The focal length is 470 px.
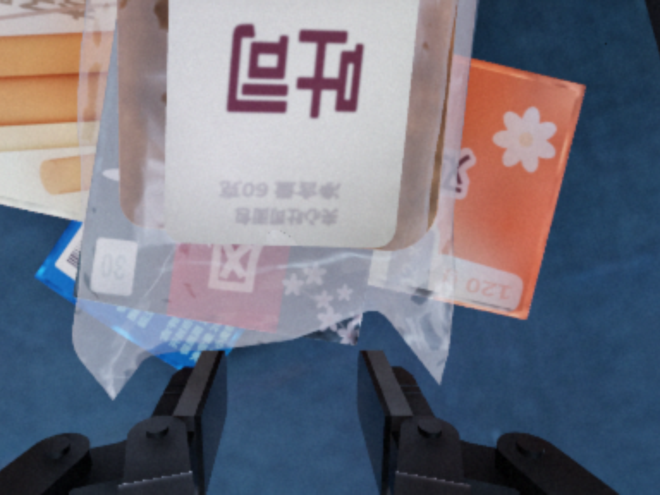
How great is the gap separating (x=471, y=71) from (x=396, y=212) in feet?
0.332

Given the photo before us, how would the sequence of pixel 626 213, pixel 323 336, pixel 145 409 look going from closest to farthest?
1. pixel 323 336
2. pixel 145 409
3. pixel 626 213

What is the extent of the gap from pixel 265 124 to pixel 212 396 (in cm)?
7.0

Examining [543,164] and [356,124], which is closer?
[356,124]

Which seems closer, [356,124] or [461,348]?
[356,124]

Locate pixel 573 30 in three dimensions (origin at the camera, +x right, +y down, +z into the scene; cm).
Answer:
(13.7, -12.4, 28.1)

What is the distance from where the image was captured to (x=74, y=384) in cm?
26.1

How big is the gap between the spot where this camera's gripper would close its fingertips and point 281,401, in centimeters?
14.6

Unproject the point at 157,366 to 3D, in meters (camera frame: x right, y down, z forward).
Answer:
(-0.101, 0.070, 0.266)

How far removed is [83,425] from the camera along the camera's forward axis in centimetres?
26.3

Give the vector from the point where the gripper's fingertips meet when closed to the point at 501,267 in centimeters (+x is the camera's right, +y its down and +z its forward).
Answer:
(7.4, -3.4, 3.9)

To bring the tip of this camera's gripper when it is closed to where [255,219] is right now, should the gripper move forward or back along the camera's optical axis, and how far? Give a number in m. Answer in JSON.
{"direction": "back", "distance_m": 0.047}

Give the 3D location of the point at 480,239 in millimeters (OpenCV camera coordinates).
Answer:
(54, -3, 177)

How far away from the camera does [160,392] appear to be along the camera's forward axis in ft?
0.876

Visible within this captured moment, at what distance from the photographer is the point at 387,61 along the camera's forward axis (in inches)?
3.56

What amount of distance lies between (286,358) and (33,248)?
6.20 inches

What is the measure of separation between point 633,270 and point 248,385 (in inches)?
9.35

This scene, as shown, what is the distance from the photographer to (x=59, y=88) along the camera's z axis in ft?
0.510

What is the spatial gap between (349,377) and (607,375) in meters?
0.155

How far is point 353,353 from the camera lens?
0.279 metres

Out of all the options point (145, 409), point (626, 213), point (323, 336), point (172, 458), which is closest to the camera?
point (172, 458)

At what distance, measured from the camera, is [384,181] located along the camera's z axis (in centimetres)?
9.4

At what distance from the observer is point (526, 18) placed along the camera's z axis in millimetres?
277

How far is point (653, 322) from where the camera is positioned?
0.980 ft

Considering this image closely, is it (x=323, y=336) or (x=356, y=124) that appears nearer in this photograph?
(x=356, y=124)

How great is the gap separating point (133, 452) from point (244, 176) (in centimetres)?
5.9

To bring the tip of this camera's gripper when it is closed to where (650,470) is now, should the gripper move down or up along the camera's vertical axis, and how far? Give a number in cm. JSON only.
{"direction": "down", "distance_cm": 9.4}
